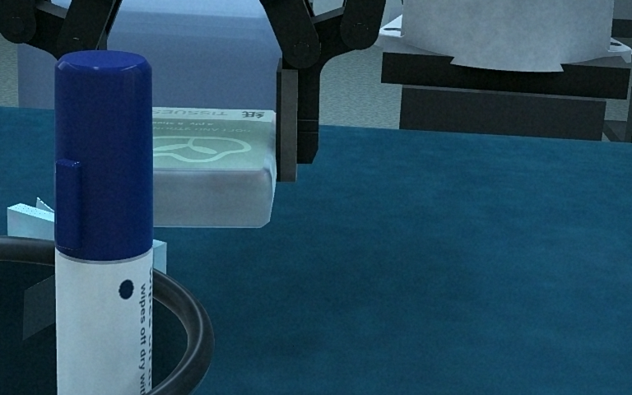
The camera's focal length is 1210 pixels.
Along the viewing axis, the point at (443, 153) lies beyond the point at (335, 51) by 29.3 cm.
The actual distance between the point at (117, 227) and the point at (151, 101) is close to 2.0 cm.
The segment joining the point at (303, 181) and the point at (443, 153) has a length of 10.2 cm.
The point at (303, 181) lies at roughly 61.1 cm from the camera.
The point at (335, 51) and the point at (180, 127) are 6.0 cm apart.
